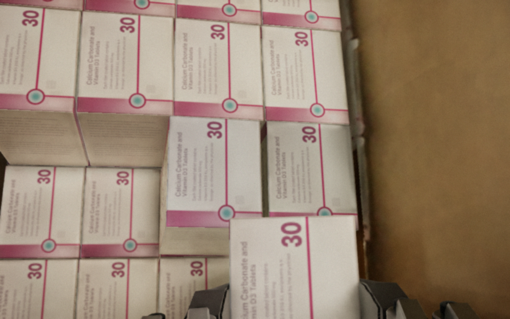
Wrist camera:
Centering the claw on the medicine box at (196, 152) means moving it five centimetres to the left and five centimetres up.
